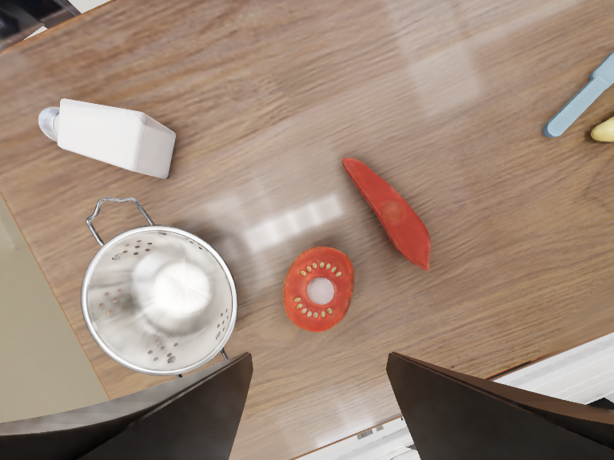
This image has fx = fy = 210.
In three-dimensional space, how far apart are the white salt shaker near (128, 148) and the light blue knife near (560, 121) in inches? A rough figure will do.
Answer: I get 12 inches.
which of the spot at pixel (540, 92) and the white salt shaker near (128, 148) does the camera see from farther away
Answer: The spot at pixel (540, 92), it's more distant.
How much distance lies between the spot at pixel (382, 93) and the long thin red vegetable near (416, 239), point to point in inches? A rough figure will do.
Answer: Approximately 5 inches.
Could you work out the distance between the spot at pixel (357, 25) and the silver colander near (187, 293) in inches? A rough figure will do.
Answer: Somewhere around 10 inches.
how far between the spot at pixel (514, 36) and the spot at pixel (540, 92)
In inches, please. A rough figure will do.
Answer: Straight line: 2 inches.
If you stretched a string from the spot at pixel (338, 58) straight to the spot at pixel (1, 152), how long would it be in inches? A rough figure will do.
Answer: They're about 11 inches apart.
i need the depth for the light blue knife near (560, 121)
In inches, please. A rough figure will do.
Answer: It's about 6 inches away.
